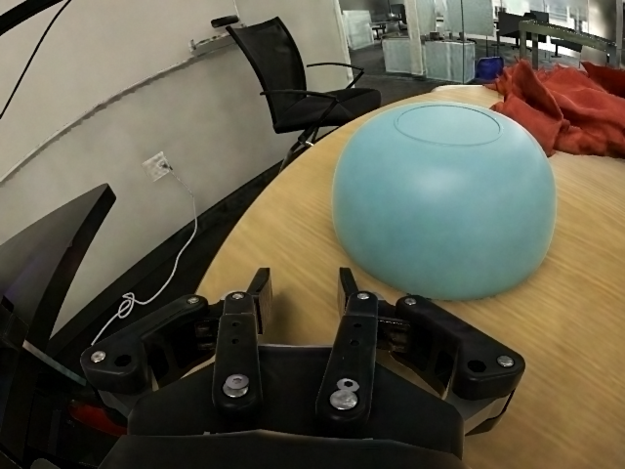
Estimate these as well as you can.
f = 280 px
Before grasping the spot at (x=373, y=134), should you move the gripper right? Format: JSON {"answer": true}
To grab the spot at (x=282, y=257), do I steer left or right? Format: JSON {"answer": "left"}
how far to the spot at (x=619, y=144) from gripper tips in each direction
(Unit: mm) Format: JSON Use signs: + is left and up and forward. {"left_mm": -355, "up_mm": 123, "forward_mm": 44}
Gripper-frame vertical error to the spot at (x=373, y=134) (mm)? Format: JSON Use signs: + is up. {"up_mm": 84}
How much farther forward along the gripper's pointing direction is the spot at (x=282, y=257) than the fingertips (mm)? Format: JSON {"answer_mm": 39}
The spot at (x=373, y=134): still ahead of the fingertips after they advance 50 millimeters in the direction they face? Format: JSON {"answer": false}
